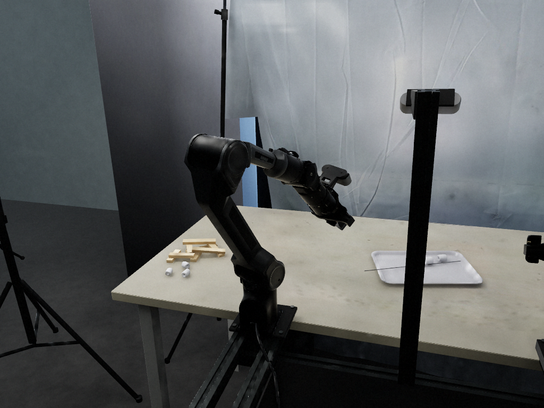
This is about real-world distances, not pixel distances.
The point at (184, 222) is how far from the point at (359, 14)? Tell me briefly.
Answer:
Approximately 1.33 m.
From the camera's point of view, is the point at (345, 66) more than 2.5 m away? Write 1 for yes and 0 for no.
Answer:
0
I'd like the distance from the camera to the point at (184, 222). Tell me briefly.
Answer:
Looks like 2.31 m.
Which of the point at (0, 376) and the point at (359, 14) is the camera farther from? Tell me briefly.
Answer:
I'd go with the point at (0, 376).
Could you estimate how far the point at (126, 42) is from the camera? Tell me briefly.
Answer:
Around 2.07 m.
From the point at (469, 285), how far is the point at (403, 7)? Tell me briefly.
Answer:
About 0.92 m.
